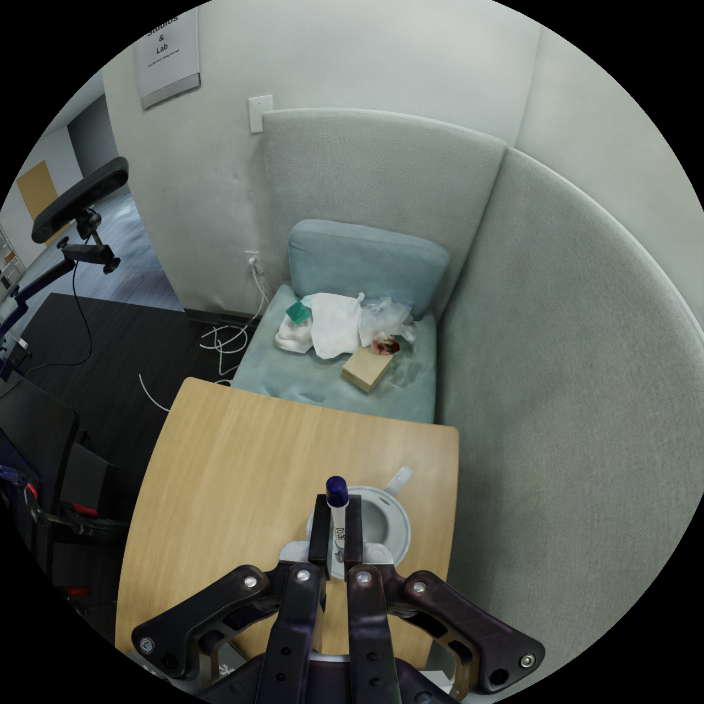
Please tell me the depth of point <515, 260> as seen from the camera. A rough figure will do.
43 cm.
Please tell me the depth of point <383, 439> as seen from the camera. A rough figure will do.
35 cm.
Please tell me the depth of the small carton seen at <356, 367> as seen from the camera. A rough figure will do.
71 cm.
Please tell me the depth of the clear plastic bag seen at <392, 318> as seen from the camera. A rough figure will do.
74 cm.
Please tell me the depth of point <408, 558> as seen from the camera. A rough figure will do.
25 cm.
